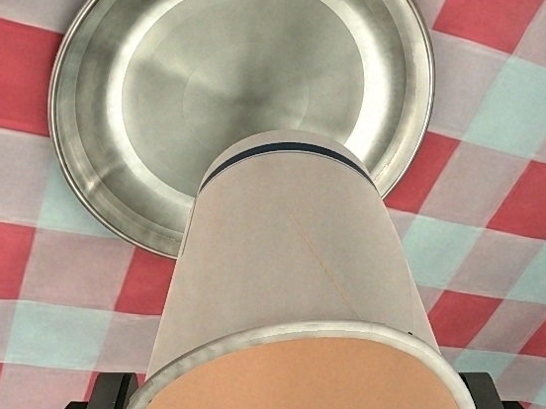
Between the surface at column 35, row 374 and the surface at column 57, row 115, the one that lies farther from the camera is the surface at column 35, row 374.
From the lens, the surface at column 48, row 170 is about 23.6cm away.
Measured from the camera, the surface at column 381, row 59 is 23.6cm away.
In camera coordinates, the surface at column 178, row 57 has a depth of 22.0cm.
